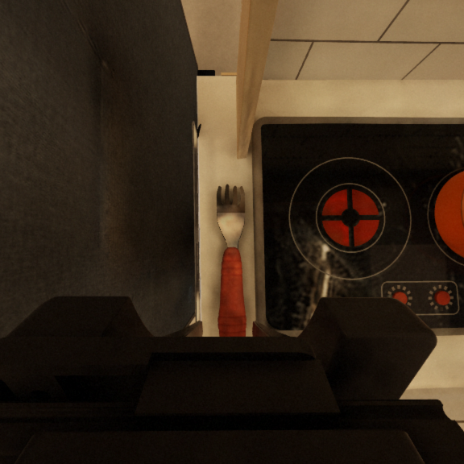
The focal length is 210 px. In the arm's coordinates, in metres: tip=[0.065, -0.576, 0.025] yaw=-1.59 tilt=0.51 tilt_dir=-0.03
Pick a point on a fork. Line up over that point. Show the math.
Fork: at (233, 232)
Going straight down, the gripper lands at: (227, 321)
Offset right in the image ≈ 0.005 m
Offset up in the image ≈ 0.069 m
Image right, in the arm's axes = (cos(yaw), sin(yaw)) = (cos(-1.59), sin(-1.59)) = (-0.019, -1.000)
Image up, in the arm's axes = (-sin(yaw), cos(yaw)) = (1.000, -0.019)
Move = offset right × image right + offset up × image up = 0.005 × (-0.019, -1.000) + 0.069 × (1.000, -0.019) = (0.069, -0.006) m
Goal = tip + move = (0.065, -0.576) + (0.069, -0.006) = (0.134, -0.582) m
Distance to move = √(0.069² + (-0.006)²) = 0.069 m
Lined up before moving (within 0.02 m)? 0.069 ≥ 0.02, so no
